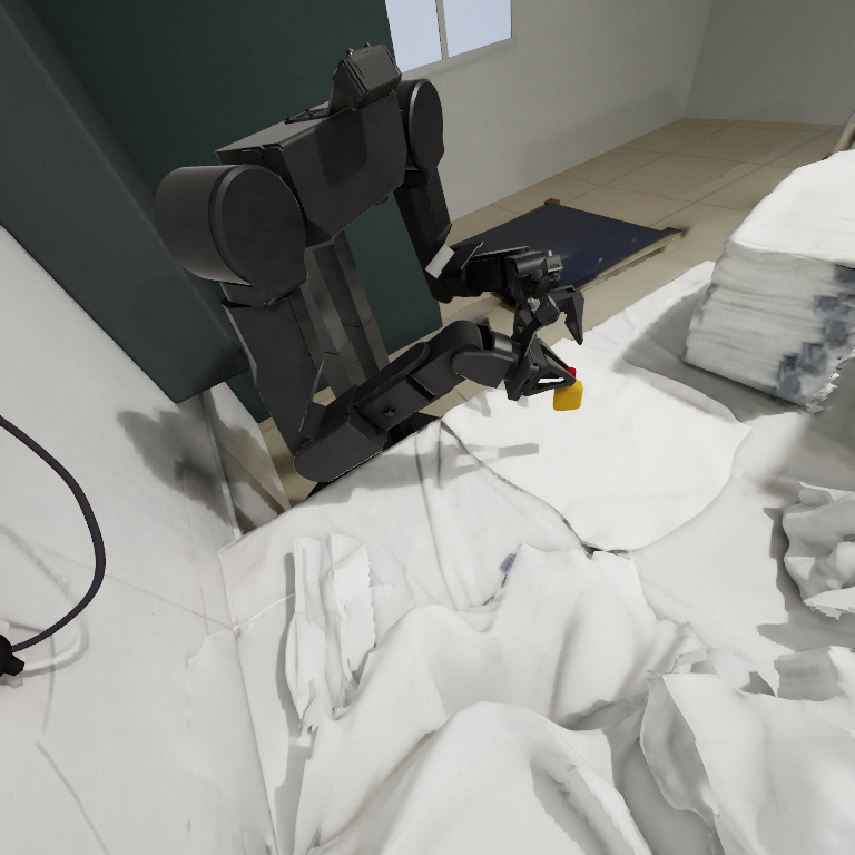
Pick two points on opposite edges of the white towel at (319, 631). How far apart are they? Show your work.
Actual span ~ 11.8 cm
Opposite edges: (288, 631), (373, 631)
Span in the image = 373 - 288 = 85 px
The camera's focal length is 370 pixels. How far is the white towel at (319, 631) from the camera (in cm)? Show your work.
Distance = focal length * actual span / span in the image = 370 * 11.8 / 85 = 51.4 cm
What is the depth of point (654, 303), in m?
0.92
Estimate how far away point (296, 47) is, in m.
1.23
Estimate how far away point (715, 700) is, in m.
0.30
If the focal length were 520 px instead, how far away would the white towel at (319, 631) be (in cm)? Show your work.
Distance = focal length * actual span / span in the image = 520 * 11.8 / 85 = 72.2 cm
